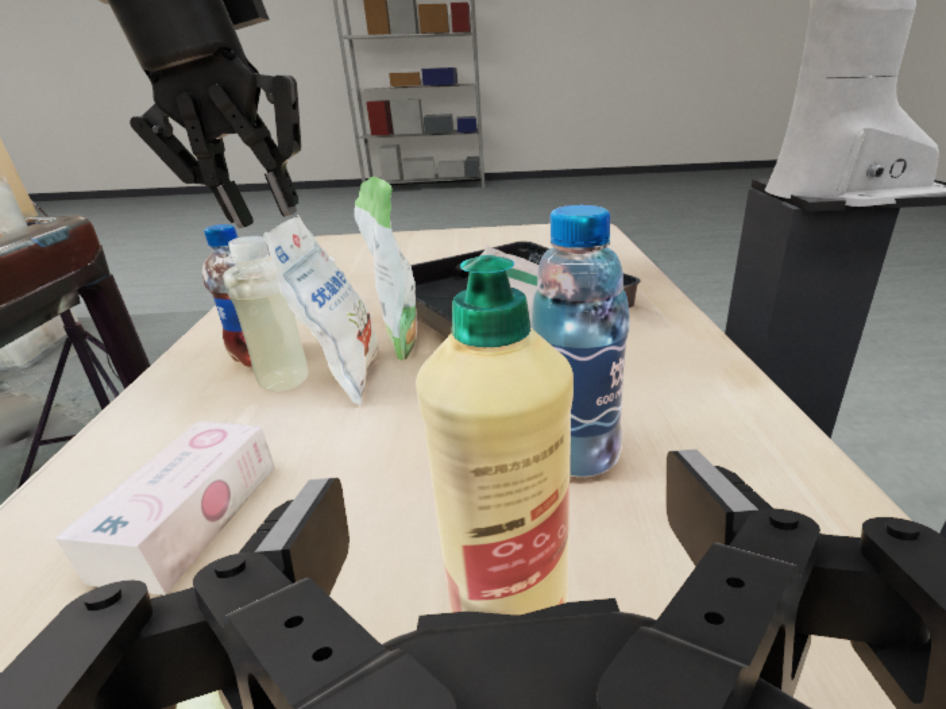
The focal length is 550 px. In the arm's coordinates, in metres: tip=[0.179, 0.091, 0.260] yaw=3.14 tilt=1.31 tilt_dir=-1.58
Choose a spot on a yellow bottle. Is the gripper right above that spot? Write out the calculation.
Yellow bottle: at (504, 424)
Spot straight below the gripper: below the image
Gap right in the image ≈ 0.001 m
Gap up in the image ≈ 0.040 m
Image right, in the arm's axes = (cos(yaw), sin(yaw)) = (cos(3.14), sin(3.14)) = (-1.000, 0.002)
Image up, in the arm's axes = (-sin(yaw), cos(yaw)) = (-0.002, -1.000)
Move = gap right * image right + gap up * image up = 0.001 * (-1.000, 0.002) + 0.040 * (-0.002, -1.000) = (-0.001, -0.040) m
Target = tip + move = (0.179, 0.091) + (-0.001, -0.040) = (0.178, 0.051) m
Distance to move = sqrt((-0.001)^2 + (-0.040)^2) = 0.040 m
Lined up (within 0.02 m)? 0.040 >= 0.02, so no
